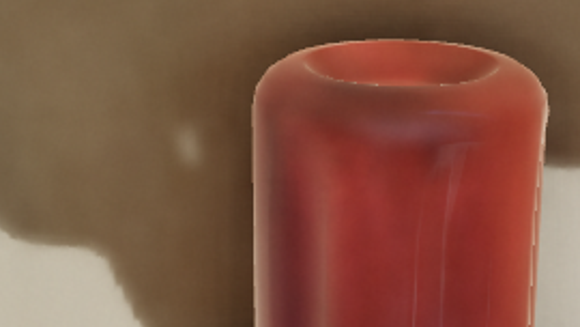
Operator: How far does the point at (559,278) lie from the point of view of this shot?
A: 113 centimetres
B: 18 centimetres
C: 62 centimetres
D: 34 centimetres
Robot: B: 18 centimetres
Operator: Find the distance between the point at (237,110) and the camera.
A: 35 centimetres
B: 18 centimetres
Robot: B: 18 centimetres
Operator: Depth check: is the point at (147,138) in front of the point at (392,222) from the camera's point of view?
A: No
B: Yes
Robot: A: No
